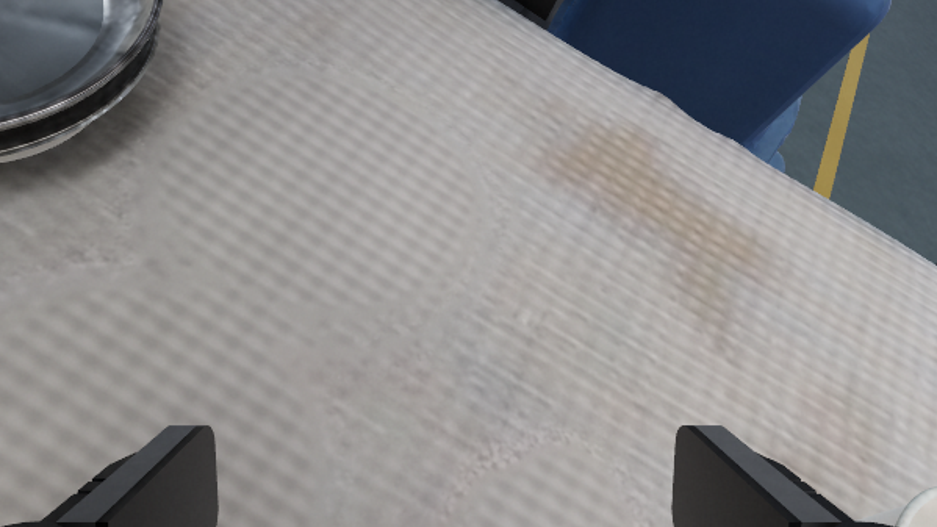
- Tell me how far into the scene the silver dish at pixel (x=2, y=22) sits, measured from the camera. In centimeters, please. Reply in plain English.
- Approximately 22.2 centimeters.
- I need to center on the silver dish at pixel (x=2, y=22). Shift left or right? Reply in plain English.
- The answer is left.
- What vertical correction in the tool frame aligns the tool tip with the silver dish at pixel (x=2, y=22) (centimeters)? Reply in plain English.
- 11.2 centimeters up in the wrist view.
